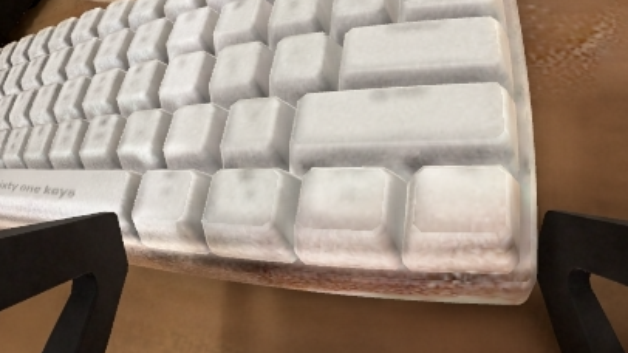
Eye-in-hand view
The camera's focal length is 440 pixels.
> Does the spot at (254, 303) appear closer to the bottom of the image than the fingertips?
Yes.
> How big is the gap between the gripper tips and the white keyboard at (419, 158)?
Approximately 1.0 inches.
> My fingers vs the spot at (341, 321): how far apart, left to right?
Right 0.1 inches.
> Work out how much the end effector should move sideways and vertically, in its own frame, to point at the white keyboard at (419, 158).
Right 0.7 inches, up 0.6 inches.
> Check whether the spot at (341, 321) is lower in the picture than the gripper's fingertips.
Yes.
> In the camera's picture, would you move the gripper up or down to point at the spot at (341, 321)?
Down.
